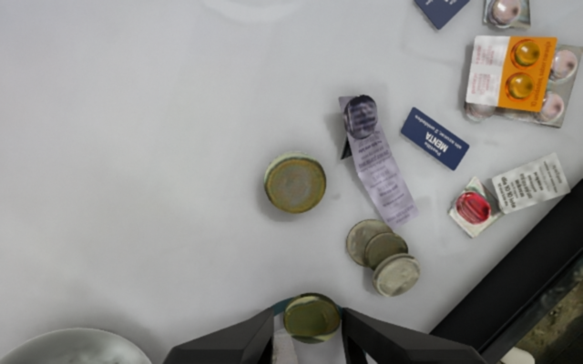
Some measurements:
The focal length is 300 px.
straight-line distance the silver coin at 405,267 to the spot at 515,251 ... 2.1 inches
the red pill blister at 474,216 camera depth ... 5.4 inches
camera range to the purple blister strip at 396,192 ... 5.4 inches
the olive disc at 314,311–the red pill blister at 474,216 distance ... 3.4 inches
